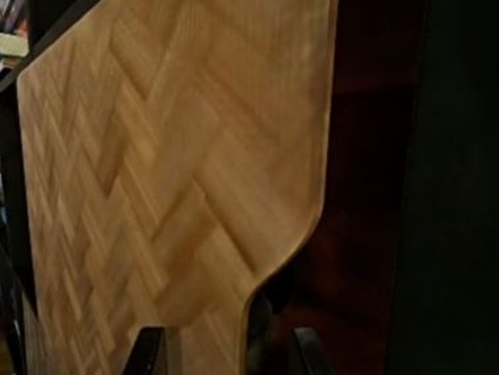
Between the spot at column 325, row 244 and the spot at column 264, row 312, which sits closer to the tool tip? the spot at column 264, row 312
